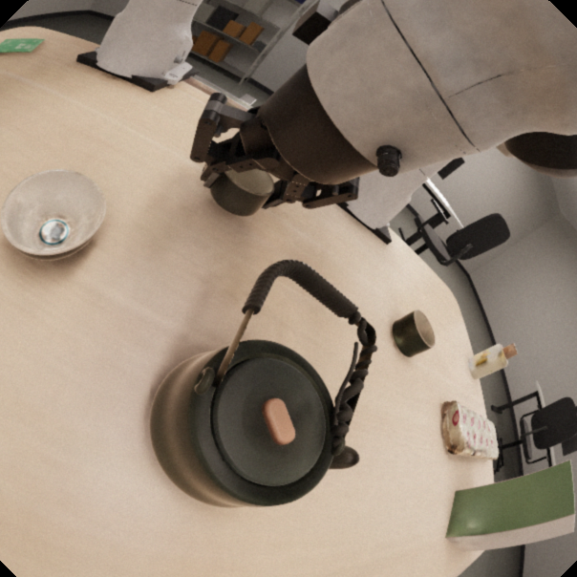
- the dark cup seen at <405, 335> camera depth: 33 cm
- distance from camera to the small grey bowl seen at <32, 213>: 12 cm
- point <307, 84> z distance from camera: 10 cm
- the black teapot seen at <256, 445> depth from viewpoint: 10 cm
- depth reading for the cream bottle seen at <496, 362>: 46 cm
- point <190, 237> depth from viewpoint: 22 cm
